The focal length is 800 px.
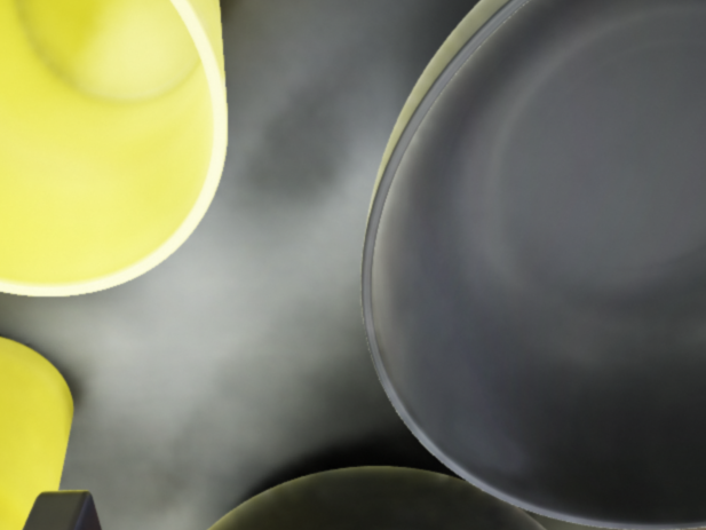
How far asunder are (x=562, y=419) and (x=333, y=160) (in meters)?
0.106

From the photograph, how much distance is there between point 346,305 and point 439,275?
4.2 centimetres

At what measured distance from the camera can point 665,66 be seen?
221 mm

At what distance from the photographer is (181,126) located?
0.199 m

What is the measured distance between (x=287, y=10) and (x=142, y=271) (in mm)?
94

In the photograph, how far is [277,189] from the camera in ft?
0.804

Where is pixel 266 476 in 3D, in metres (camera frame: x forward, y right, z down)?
(0.305, -0.033, 0.081)

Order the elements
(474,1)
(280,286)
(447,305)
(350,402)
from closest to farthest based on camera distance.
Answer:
(474,1) < (447,305) < (280,286) < (350,402)

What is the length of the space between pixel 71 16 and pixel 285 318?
0.113m

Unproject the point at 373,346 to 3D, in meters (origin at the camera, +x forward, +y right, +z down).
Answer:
(0.195, 0.005, 0.020)

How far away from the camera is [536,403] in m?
0.248

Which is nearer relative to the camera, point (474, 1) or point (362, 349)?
point (474, 1)

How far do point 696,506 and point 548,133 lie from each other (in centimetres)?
11.6

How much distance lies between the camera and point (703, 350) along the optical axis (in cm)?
25.5

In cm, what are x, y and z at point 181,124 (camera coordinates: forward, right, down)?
(20.0, -4.3, -3.5)

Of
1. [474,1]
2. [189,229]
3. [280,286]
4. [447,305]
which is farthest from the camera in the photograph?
[280,286]

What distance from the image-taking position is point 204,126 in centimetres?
17.6

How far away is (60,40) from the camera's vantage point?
218 mm

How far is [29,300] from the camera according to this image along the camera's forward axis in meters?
0.264

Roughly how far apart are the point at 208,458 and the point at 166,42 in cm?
15.6

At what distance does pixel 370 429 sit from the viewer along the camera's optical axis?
0.294 m

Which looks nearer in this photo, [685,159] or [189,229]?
[189,229]
